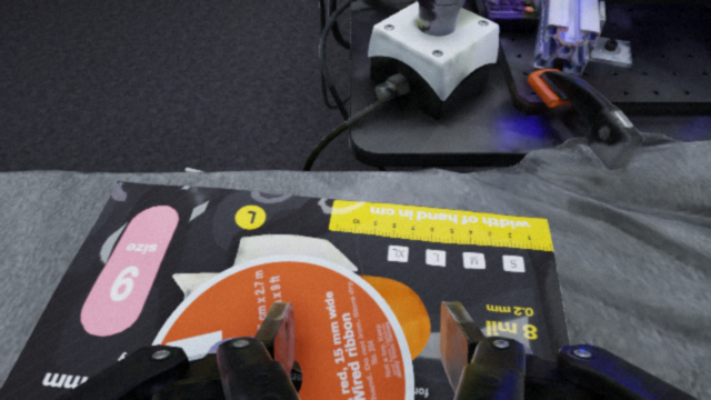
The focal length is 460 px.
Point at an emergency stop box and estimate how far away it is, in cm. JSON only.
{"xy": [417, 49], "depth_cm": 34.0}
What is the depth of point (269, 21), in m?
1.779
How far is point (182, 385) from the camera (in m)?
0.109
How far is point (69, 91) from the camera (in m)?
1.517
